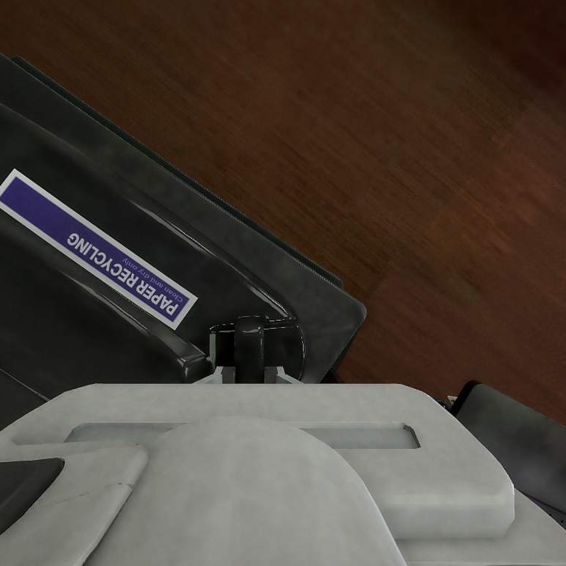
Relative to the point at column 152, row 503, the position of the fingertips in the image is higher.
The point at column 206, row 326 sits 5.2 cm from the gripper's fingertips.
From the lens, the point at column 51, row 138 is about 20.4 cm away.
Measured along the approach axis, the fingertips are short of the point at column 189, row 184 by 7.6 cm.
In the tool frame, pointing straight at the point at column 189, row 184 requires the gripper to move up.
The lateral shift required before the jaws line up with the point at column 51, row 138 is 16.6 cm left.
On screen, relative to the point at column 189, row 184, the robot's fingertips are lower.
